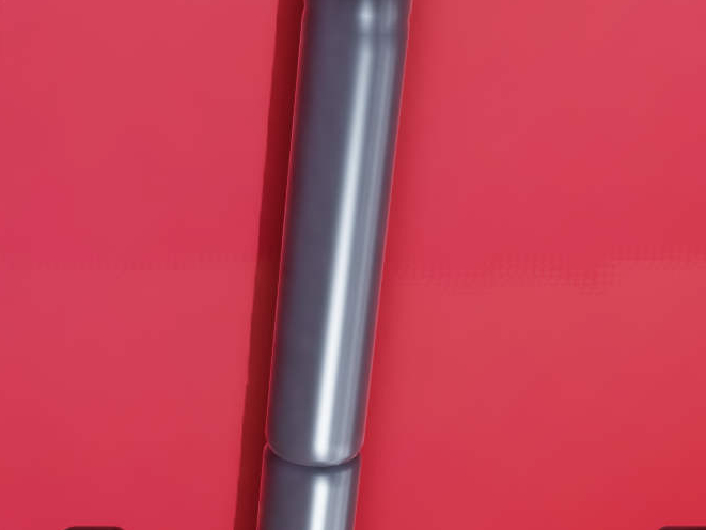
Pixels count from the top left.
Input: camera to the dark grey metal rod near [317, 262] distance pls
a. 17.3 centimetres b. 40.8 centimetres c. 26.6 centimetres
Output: a
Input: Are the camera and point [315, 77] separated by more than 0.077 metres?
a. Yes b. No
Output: a
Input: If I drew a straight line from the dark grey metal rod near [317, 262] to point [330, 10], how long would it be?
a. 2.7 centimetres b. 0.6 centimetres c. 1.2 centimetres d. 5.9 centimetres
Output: a
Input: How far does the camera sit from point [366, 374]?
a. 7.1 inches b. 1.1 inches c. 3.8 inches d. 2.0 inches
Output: a
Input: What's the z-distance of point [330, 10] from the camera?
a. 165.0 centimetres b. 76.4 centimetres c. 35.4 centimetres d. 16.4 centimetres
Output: d
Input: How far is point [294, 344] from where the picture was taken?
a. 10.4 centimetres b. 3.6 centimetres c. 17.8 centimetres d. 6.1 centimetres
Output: c
